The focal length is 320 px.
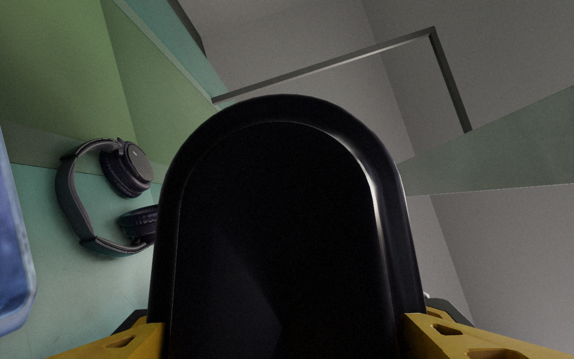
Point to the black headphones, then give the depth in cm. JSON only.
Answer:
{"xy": [126, 179], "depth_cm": 50.7}

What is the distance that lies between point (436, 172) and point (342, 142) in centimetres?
192.2

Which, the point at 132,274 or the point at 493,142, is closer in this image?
the point at 132,274

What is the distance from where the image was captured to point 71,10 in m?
0.553

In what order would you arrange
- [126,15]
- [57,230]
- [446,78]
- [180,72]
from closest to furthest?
[57,230], [126,15], [180,72], [446,78]

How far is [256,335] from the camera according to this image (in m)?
0.089

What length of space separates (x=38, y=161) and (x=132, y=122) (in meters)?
0.288

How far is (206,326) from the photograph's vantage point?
85 mm

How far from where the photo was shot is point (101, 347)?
0.074 meters

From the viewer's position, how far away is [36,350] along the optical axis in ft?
1.003

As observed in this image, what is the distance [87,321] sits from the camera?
0.377 meters

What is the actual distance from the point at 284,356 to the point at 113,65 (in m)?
0.715

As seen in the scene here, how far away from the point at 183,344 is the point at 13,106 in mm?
428

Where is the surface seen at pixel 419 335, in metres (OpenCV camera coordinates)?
(0.033, 0.038, 0.078)

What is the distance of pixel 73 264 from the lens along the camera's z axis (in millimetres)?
382

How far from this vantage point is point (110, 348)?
0.073 m

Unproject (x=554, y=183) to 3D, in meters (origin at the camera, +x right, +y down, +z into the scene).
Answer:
(0.853, 0.012, 1.007)

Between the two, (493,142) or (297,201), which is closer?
(297,201)
